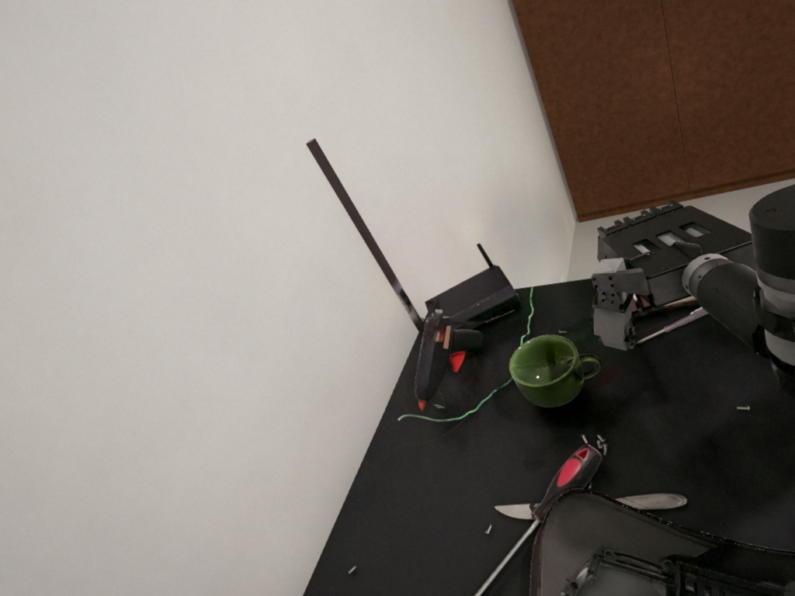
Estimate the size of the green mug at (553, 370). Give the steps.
Actual size ≈ 10.3 cm
Edges: (523, 343), (579, 393)
Size in pixels = √((579 − 523)² + (393 − 343)²) = 75 px
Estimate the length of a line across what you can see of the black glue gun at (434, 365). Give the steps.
Actual size ≈ 13.1 cm
Edges: (416, 398), (456, 329)
Size in pixels = √((456 − 416)² + (398 − 329)²) = 80 px
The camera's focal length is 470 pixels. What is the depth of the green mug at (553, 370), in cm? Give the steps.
Distance from the camera = focal length × actual size / size in pixels = 470 × 10.3 / 75 = 64.5 cm
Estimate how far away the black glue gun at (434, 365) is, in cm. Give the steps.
Distance from the camera = focal length × actual size / size in pixels = 470 × 13.1 / 80 = 77.0 cm
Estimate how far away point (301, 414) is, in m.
0.689
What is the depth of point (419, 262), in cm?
103.8
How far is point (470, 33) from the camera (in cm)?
149.5
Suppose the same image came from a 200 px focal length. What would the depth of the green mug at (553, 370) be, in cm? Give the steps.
Distance from the camera = focal length × actual size / size in pixels = 200 × 10.3 / 75 = 27.5 cm
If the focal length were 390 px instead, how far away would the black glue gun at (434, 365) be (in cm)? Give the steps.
Distance from the camera = focal length × actual size / size in pixels = 390 × 13.1 / 80 = 63.9 cm
